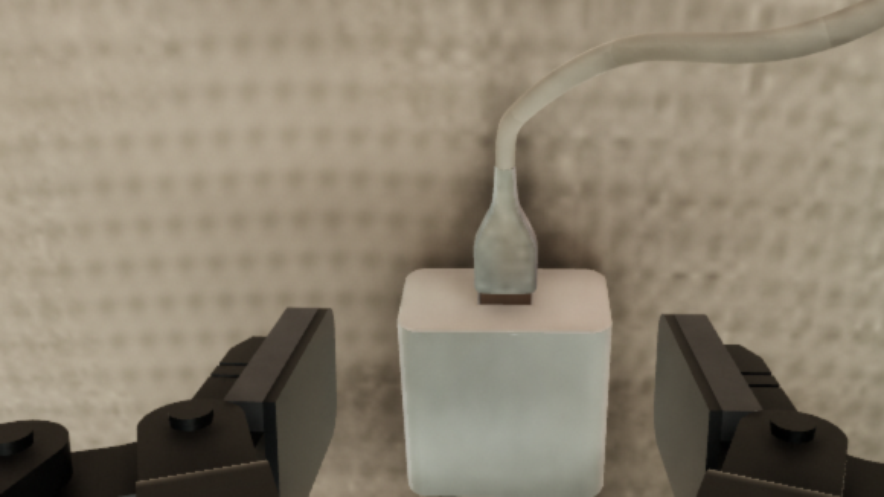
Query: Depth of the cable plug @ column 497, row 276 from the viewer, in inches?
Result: Close to 8.7 inches.
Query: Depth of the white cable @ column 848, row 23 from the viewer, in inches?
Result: Close to 4.8 inches.
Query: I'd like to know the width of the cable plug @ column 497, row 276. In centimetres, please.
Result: Maybe 1.4 centimetres.
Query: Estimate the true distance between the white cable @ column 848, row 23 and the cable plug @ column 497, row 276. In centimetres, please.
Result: Looks like 11.6 centimetres.
